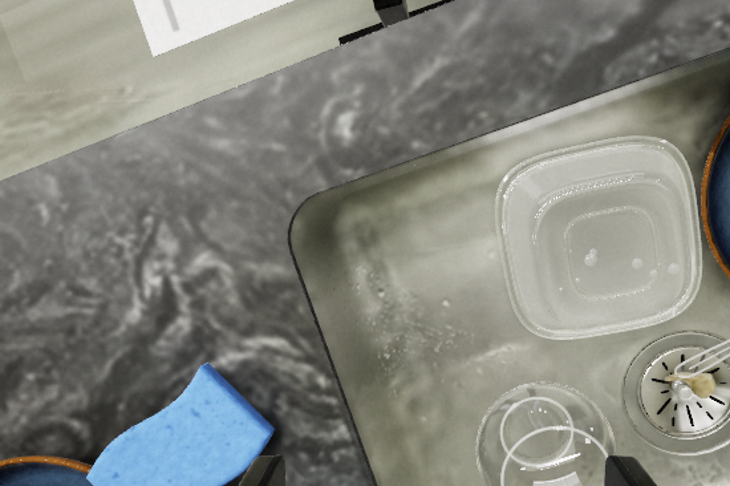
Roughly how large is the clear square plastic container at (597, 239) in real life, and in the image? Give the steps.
Physical size ≈ 16.5 cm
Opposite edges: (500, 256), (697, 220)
Size in the image = √((697 - 500)² + (256 - 220)²) = 200 px
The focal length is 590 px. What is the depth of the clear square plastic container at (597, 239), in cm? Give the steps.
Distance = focal length × physical size / size in the image = 590 × 16.5 / 200 = 48.7 cm
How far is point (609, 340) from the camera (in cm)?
54.1
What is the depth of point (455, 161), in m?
0.50
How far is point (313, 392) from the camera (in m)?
0.42
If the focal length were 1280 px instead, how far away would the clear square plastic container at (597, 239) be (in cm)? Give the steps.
Distance = focal length × physical size / size in the image = 1280 × 16.5 / 200 = 105.6 cm
